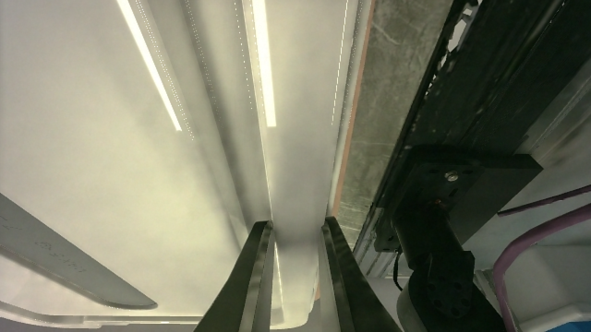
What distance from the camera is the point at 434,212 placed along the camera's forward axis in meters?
0.286

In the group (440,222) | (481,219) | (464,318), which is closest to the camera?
(464,318)

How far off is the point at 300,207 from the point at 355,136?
0.204m

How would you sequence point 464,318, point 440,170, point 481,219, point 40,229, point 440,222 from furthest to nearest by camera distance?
point 481,219
point 440,222
point 440,170
point 464,318
point 40,229

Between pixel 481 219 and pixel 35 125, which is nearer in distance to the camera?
pixel 35 125

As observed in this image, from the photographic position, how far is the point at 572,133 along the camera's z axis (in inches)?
9.92

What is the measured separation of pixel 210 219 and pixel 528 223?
1.673ft

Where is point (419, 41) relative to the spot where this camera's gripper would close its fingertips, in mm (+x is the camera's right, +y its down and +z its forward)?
(98, -129, 101)

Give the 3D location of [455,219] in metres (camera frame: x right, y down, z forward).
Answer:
(0.219, 0.074, 0.327)

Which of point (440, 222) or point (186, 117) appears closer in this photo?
point (186, 117)

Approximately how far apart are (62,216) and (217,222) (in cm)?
4.6

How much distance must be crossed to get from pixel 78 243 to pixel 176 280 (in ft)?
0.142

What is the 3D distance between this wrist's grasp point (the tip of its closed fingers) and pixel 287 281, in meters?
0.032

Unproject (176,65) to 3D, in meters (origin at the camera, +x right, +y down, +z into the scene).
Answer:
(-0.021, -0.018, 0.042)

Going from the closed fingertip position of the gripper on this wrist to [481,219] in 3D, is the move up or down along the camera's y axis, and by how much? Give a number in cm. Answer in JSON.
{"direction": "down", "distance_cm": 4.4}

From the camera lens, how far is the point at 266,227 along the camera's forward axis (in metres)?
0.076

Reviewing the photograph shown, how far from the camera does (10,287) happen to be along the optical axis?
119 millimetres

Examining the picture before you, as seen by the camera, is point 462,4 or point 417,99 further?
point 417,99

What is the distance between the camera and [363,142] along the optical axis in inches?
10.39

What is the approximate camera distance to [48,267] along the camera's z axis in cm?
10.6

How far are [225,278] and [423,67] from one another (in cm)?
21.8

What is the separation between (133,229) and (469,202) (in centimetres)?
35.0

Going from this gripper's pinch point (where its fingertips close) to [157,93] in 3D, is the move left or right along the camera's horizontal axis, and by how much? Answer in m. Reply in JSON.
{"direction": "left", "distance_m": 0.026}

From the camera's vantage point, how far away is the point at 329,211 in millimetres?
82

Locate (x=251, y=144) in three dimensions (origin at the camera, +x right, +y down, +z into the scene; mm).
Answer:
(-12, -6, 64)

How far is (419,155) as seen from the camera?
0.269 metres

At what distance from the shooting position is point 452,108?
0.760 ft
